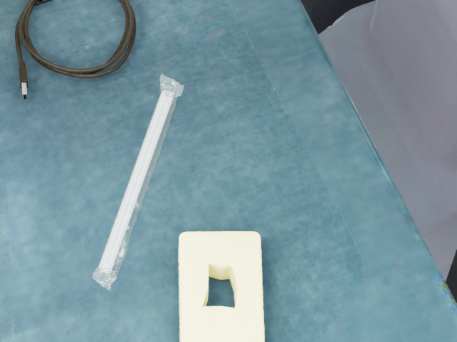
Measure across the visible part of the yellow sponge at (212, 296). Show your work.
Physical span ≈ 7.2 cm
Opposite edges: (177, 296), (263, 296)
Span in pixels = 263 - 177 = 86 px
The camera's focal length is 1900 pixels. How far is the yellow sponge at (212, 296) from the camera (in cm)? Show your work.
Depth = focal length * physical span / span in pixels = 1900 * 7.2 / 86 = 159.1 cm
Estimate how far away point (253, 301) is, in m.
1.597
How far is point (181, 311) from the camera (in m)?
1.592
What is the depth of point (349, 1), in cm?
211.3
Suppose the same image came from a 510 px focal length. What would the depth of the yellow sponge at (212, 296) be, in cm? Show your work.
Depth = focal length * physical span / span in pixels = 510 * 7.2 / 86 = 42.7 cm
